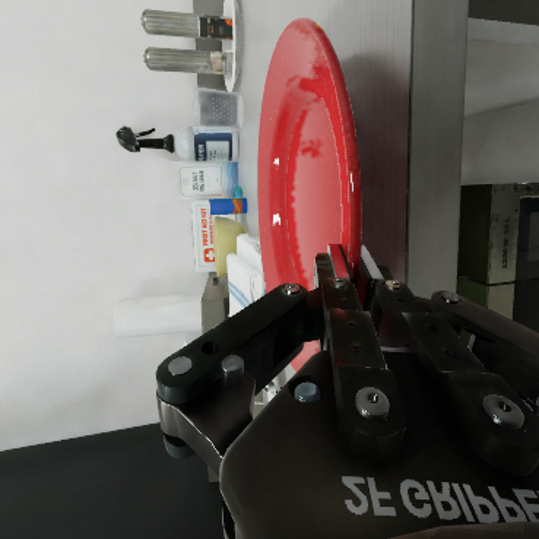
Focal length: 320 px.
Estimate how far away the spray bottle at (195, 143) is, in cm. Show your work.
Real size ≈ 30.5 cm
Edge pixels: (118, 143), (239, 143)
Size in pixels = 239 − 118 = 121 px
Distance from the camera = focal length × real size ÷ size in pixels = 320 × 30.5 ÷ 121 = 80.7 cm
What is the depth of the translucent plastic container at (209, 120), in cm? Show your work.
Real size ≈ 11.5 cm
Edge pixels: (193, 109), (243, 109)
Size in pixels = 243 − 193 = 50 px
Distance from the camera = focal length × real size ÷ size in pixels = 320 × 11.5 ÷ 50 = 73.6 cm
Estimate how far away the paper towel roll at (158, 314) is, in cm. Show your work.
Real size ≈ 9.9 cm
Edge pixels: (157, 296), (160, 334)
Size in pixels = √((160 − 157)² + (334 − 296)²) = 38 px
Distance from the camera = focal length × real size ÷ size in pixels = 320 × 9.9 ÷ 38 = 83.4 cm
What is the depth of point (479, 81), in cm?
39.7
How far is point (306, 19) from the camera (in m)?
0.180
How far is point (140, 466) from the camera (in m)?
0.796
